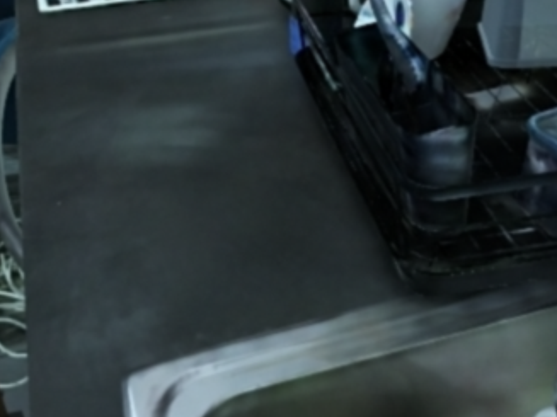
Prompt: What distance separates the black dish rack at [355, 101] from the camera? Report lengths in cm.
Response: 55.2

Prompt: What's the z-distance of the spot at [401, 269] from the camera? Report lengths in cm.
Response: 54.5

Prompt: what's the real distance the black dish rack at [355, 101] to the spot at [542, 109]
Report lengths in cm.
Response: 29.2

